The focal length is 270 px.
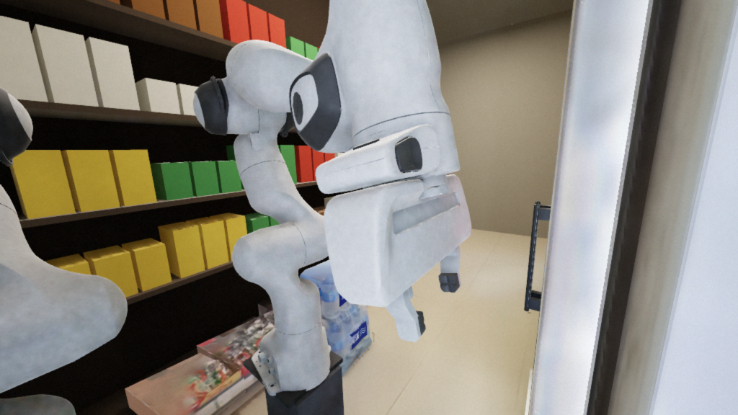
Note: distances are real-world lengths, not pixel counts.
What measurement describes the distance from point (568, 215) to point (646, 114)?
0.257ft

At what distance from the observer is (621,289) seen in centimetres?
19.6

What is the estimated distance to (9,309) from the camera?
296 mm

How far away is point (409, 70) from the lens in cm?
19.8

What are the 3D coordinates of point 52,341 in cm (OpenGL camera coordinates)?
(-36.7, -15.6, -30.9)

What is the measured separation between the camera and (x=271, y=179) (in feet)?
1.96

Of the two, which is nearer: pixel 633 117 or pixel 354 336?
pixel 633 117

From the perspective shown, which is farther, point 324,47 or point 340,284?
point 324,47

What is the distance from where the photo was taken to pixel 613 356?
20.6cm

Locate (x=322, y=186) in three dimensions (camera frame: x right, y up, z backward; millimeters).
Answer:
(-33, 15, -188)

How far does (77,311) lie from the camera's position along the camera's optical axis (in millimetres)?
328

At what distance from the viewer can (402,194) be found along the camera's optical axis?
17.3cm

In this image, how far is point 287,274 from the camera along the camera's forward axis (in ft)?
1.83

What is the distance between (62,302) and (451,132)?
485 millimetres

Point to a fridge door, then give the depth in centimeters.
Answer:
(612,37), 16.9 centimeters

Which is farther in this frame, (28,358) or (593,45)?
(28,358)

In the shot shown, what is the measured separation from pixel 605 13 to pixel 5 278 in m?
0.63

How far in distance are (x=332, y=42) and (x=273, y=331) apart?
680 millimetres
